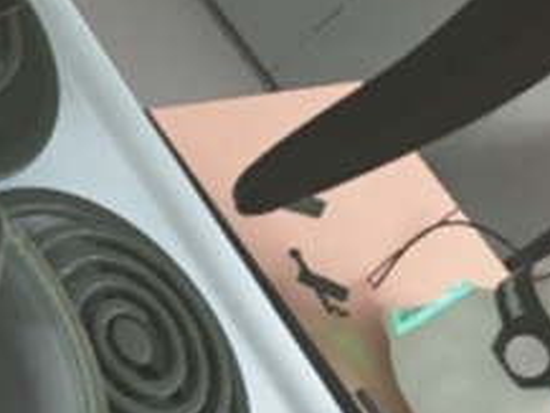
The spot at <530, 82> is how far from the camera?
Answer:
Roughly 29.0 cm from the viewpoint.
Can you estimate how far the spot at <383, 107> is from the spot at <51, 196>?
Answer:
I get 32.9 cm.
Which is closer to the camera if you compare the spot at <51, 196> and the spot at <437, 247>?
Answer:
The spot at <51, 196> is nearer.
Give the 3D distance separating the spot at <196, 406> and the spot at <462, 36>.
Answer:
30.7 cm or so.
